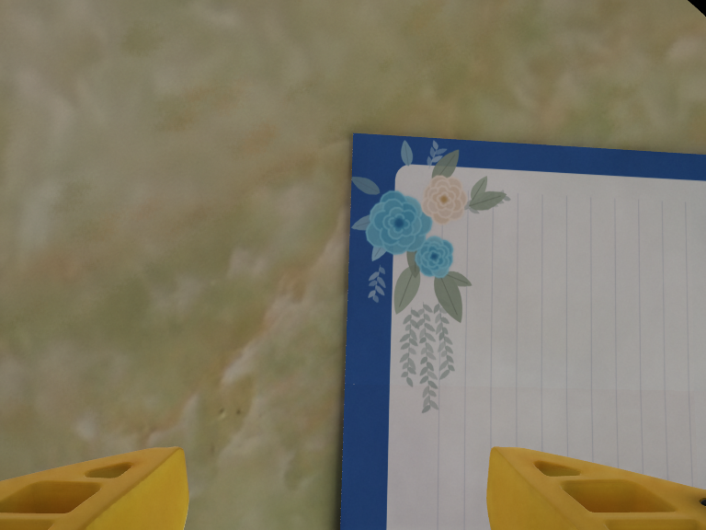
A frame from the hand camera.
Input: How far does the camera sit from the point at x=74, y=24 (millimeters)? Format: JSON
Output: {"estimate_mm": 177}
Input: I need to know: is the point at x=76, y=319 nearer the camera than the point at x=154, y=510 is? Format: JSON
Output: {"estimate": false}
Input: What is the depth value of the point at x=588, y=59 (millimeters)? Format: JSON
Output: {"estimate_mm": 193}
